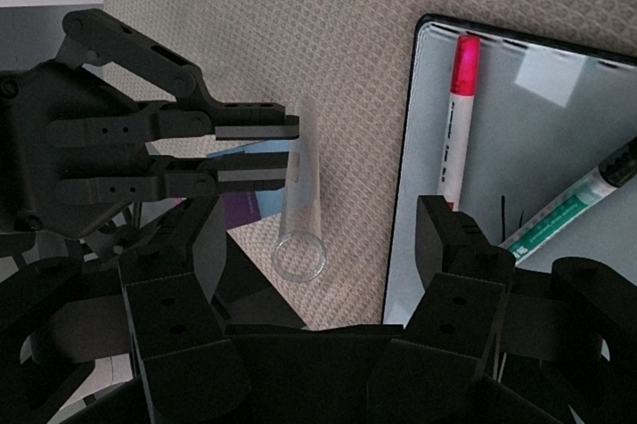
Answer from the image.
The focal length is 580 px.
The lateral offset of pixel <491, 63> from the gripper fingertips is 10.9 cm right.
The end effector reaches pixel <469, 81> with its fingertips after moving 9.5 cm right, 0.8 cm up and 22.7 cm forward.
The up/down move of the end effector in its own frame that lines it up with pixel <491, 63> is 1.9 cm up.
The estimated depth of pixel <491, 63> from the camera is 38.1 cm.
